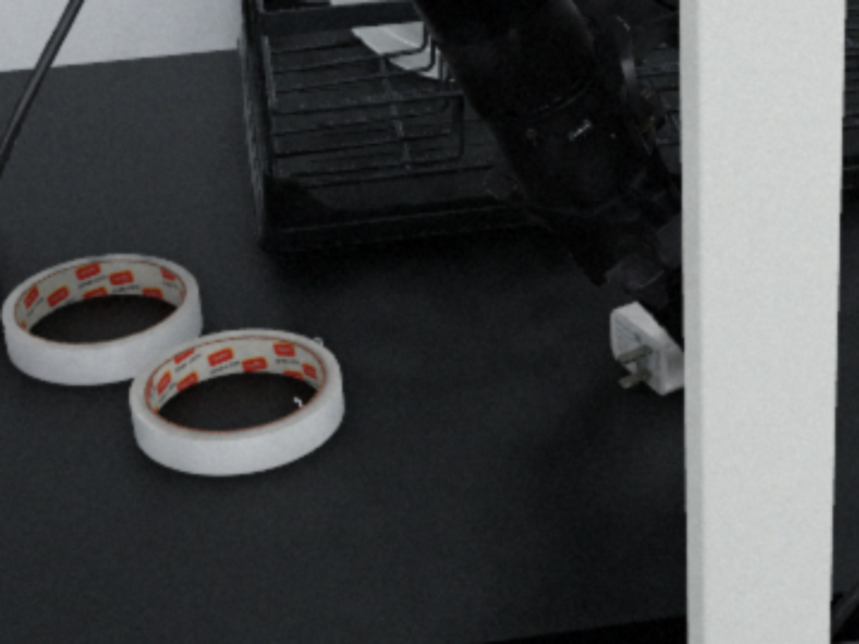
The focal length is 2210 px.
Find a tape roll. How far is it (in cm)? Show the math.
Position in the image: (46, 295)
Opposite edges: (5, 333), (200, 305)
Size in the image = √((200 - 5)² + (333 - 305)²) = 197 px
Actual size ≈ 8.9 cm
Distance from the camera = focal length · actual size / size in the image = 2210 · 8.9 / 197 = 99.8 cm
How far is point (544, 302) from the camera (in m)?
1.064
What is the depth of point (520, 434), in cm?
96.4
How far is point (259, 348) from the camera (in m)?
1.007
